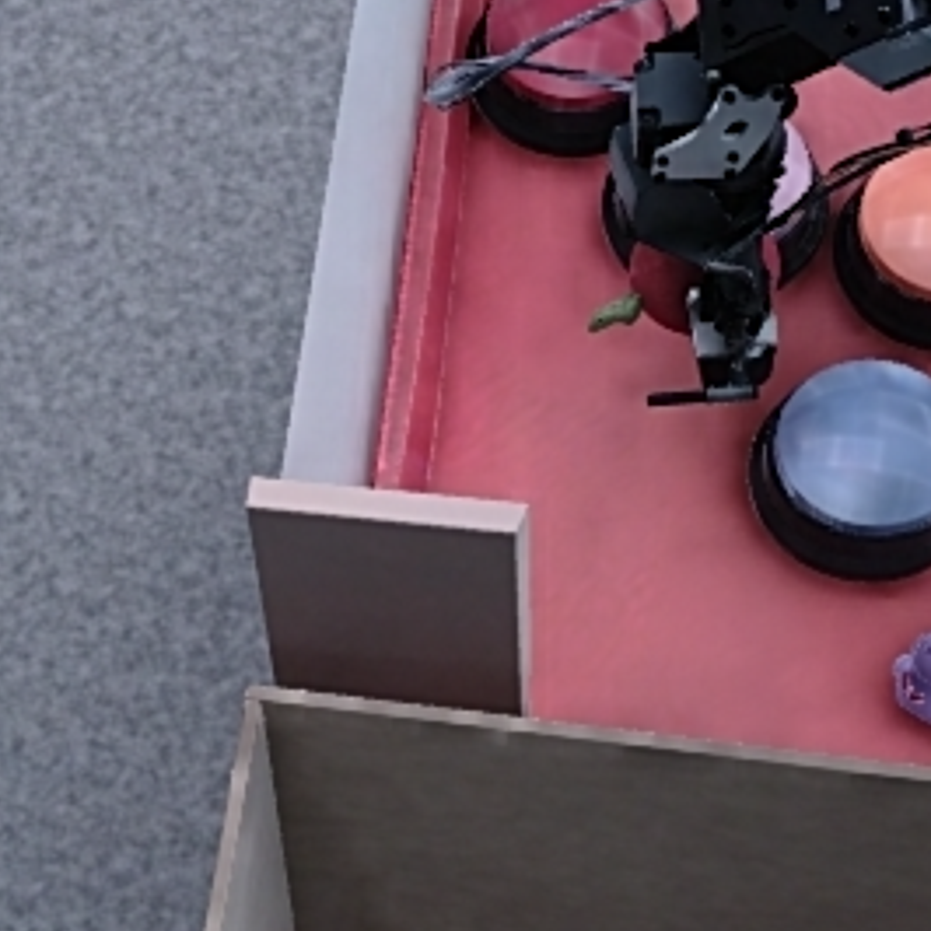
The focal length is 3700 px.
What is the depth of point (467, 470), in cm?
146.0
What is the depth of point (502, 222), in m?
1.509
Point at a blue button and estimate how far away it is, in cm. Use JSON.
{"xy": [883, 474], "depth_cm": 138.9}
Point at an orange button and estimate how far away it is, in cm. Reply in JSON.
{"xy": [901, 267], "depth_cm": 143.3}
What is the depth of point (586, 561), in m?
1.435
